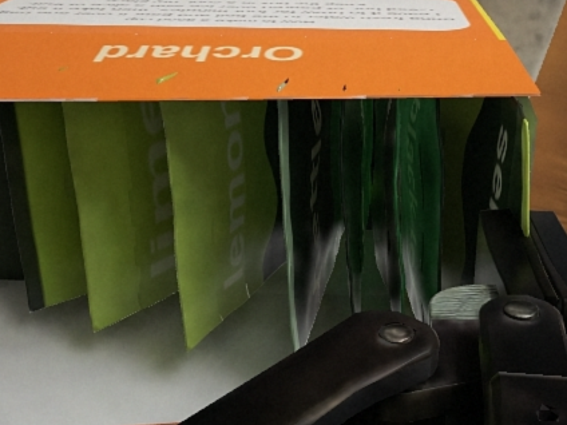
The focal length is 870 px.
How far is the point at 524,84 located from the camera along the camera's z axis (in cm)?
16.3

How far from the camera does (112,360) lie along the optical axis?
8.26 inches

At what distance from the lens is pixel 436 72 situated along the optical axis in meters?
0.172

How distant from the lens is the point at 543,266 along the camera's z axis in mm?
140

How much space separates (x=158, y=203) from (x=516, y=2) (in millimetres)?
154

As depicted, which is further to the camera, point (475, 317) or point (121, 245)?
point (121, 245)

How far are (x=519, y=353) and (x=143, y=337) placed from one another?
0.401ft

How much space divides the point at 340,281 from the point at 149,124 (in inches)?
2.55

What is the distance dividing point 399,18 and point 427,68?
47 mm

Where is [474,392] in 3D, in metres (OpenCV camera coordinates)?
(0.026, 0.024, 0.118)

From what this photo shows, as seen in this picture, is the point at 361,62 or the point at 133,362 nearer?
the point at 361,62

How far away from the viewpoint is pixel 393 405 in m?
0.115

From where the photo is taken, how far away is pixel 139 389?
0.666 feet

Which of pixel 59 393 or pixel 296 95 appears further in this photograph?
pixel 59 393

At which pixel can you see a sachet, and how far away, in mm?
(352, 193), 180 mm

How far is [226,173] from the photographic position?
196mm

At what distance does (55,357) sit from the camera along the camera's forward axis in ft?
0.695

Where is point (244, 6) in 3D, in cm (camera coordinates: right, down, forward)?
(-1.0, -5.5, 23.3)
